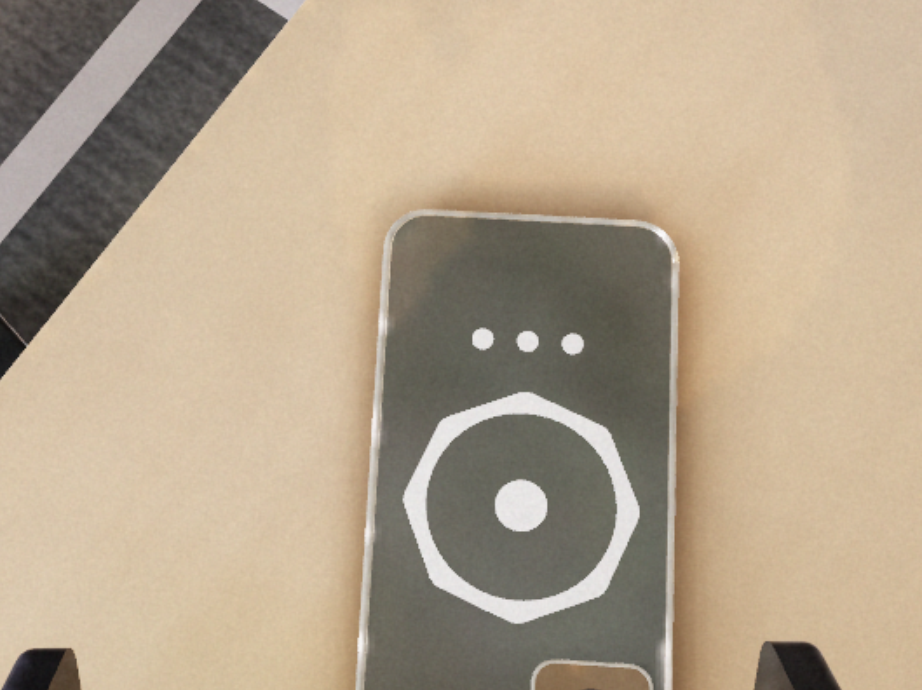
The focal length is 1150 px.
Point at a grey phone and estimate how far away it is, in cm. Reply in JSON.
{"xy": [516, 324], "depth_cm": 28.3}
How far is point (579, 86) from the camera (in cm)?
30.6
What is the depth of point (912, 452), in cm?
28.7
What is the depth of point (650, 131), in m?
0.30
